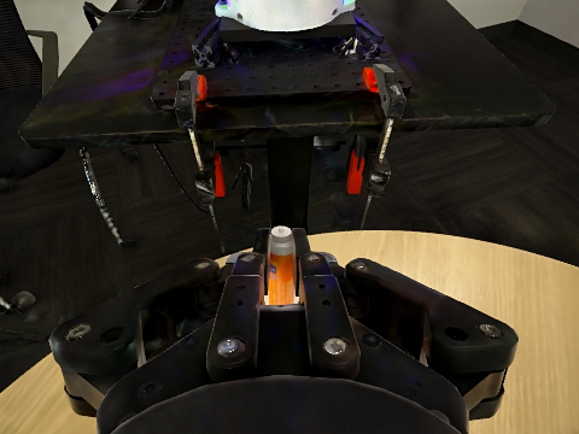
Which has the lower depth value, point [509, 338] or point [68, 34]? Point [509, 338].
Is point [76, 34] further back in the scene than point [478, 405]? Yes.
what is distance of point [407, 29] to the camera 48 centimetres.
the depth at point [415, 209]? 132 centimetres.
Camera-to-point [241, 327] range? 8 centimetres.
How far does point [241, 327] sit from point [68, 34]? 165 centimetres.
